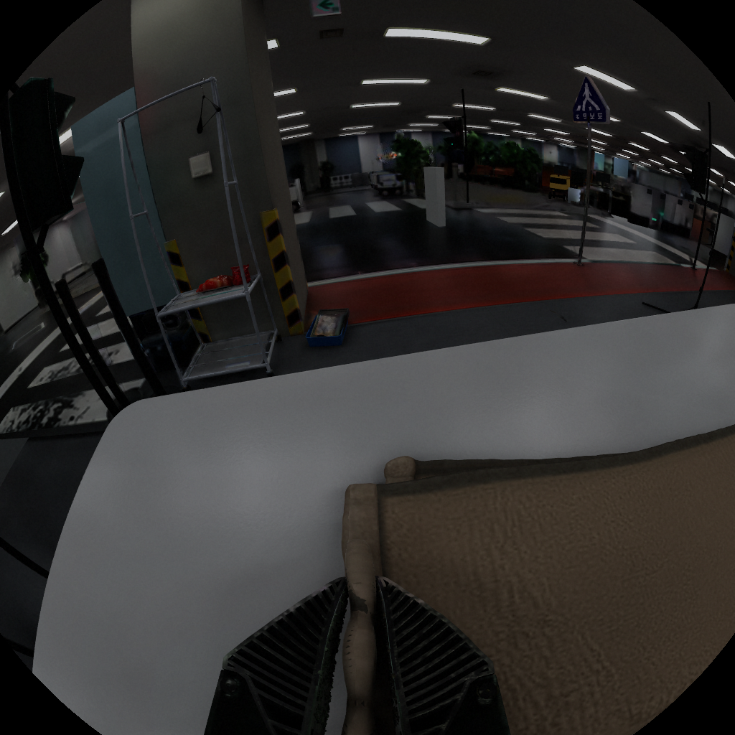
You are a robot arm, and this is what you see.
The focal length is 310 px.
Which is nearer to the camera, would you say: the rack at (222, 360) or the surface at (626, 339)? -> The surface at (626, 339).
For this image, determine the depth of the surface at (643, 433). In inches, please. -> Approx. 6in.
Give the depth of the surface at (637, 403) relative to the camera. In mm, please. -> Approx. 187mm.
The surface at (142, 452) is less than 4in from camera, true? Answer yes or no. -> No.
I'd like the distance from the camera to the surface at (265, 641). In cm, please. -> Approx. 6cm.
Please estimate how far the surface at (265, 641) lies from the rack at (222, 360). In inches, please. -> Approx. 70in.
